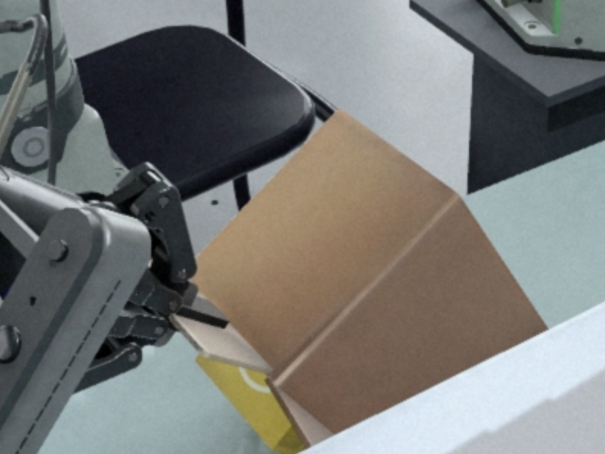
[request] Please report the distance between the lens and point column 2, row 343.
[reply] 444 mm
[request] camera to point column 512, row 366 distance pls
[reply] 292 mm
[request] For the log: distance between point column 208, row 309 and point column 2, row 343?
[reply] 189 mm
